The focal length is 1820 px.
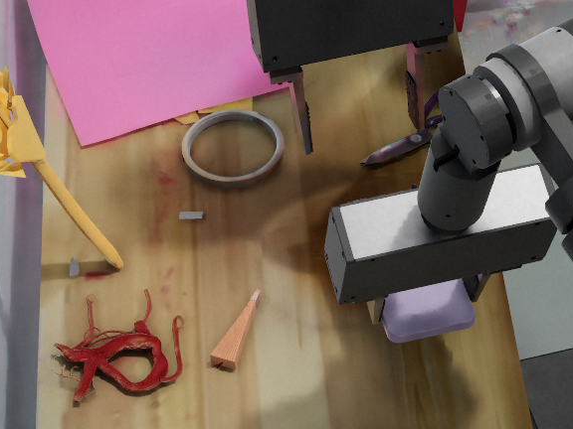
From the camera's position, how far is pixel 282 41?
4.628 ft

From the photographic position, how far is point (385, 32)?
1428 mm

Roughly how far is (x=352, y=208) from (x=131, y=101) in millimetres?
461

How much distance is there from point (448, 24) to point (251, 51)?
1.020ft

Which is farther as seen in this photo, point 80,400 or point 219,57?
point 219,57

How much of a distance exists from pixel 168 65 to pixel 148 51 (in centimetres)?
2.8

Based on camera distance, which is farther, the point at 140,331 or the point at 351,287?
the point at 140,331

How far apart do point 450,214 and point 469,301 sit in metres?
0.21

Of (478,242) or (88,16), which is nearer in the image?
(478,242)

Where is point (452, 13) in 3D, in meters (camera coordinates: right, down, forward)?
(0.130, -0.159, 1.433)

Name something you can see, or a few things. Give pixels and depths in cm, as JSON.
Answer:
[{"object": "yellow paper fan wand", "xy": [2, 138], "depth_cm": 143.9}]

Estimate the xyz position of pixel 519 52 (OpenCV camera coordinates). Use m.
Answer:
(0.143, -0.100, 1.118)

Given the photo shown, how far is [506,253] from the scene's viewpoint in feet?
4.28

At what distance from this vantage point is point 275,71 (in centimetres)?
142.7

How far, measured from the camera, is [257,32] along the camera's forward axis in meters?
1.41

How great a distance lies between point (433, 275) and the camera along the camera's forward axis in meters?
1.31

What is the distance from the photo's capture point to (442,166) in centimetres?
115.8

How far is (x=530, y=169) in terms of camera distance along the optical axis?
4.183 feet
